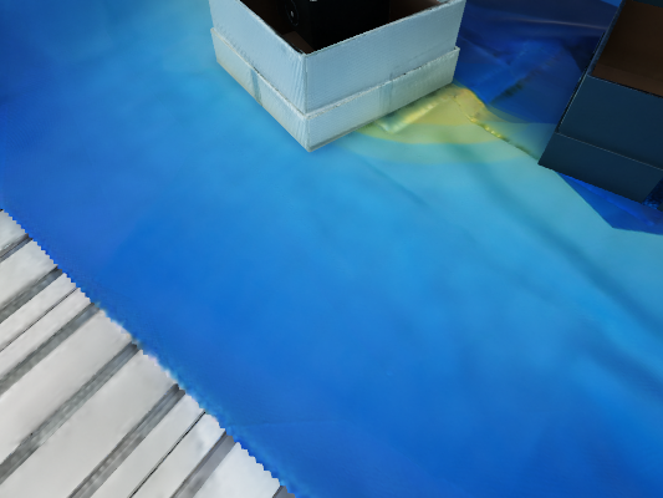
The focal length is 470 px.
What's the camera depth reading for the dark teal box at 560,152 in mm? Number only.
339

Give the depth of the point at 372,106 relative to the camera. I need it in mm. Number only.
366

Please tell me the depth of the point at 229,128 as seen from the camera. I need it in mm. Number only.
376

